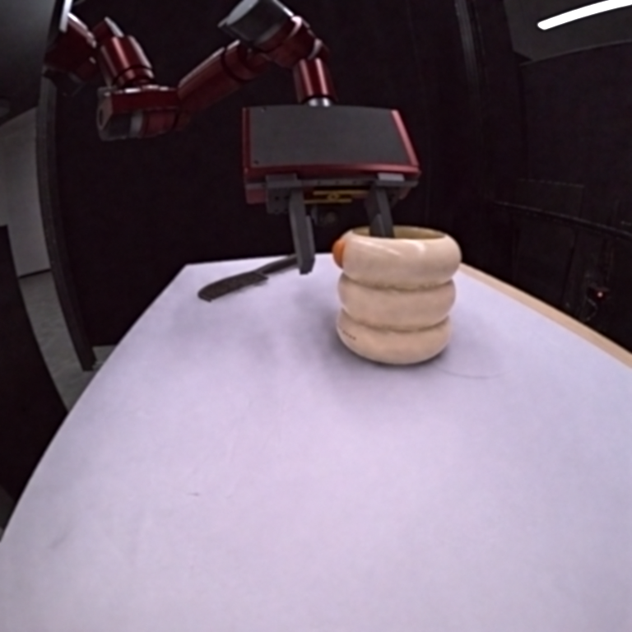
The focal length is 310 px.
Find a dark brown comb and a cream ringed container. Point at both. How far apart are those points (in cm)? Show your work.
Dark brown comb: pixel (206, 292), depth: about 41.1 cm
Cream ringed container: pixel (392, 283), depth: about 21.0 cm
Gap across the image: about 20.6 cm
Depth gap = 41.1 - 21.0 = 20.1 cm
Distance = sqrt(gap across the image^2 + depth gap^2) = sqrt(20.6^2 + 20.1^2) = 28.8 cm
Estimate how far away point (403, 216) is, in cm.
142.8
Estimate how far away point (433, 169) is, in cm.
140.3
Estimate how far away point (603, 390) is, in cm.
17.2
